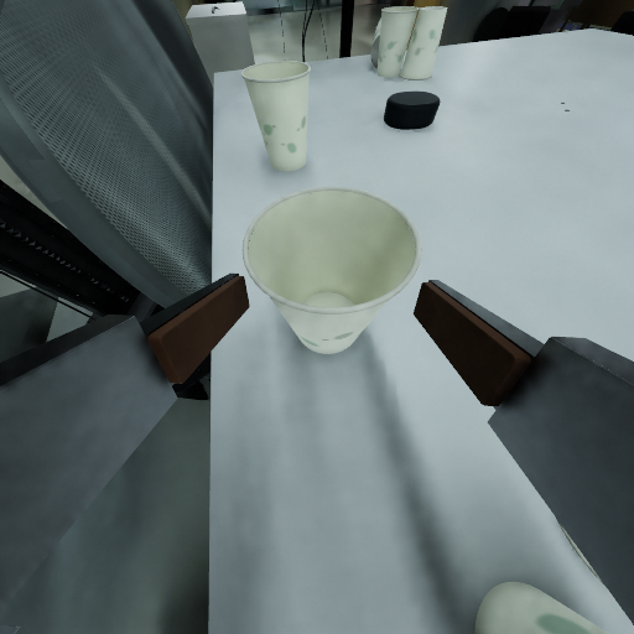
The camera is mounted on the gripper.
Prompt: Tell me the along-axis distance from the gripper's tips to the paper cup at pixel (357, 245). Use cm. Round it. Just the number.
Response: 5

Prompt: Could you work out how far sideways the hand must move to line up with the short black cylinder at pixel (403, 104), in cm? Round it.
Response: right: 10

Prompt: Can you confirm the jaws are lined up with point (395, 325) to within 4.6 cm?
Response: No.

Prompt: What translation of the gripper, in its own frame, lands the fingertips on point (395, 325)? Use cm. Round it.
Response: right: 5, down: 5 and forward: 6

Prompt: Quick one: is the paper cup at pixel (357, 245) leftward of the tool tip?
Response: No.

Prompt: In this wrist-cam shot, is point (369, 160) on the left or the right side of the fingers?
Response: right

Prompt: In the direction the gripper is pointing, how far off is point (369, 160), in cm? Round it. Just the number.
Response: 27

